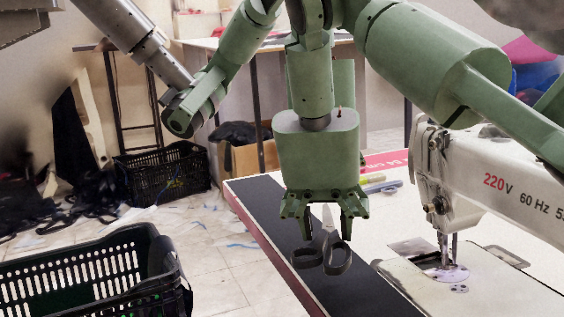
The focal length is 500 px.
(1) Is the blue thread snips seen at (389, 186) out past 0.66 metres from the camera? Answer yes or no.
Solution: yes
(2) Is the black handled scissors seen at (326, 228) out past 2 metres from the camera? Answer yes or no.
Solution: no
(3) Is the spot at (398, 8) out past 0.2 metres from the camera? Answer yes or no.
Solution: yes
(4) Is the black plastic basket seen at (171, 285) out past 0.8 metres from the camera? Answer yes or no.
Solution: yes
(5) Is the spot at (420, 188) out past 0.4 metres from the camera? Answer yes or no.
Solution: yes
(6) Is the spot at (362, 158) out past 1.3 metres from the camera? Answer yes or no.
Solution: no
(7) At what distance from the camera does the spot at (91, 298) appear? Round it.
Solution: 1.46 metres
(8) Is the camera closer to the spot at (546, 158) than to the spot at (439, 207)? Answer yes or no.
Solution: yes
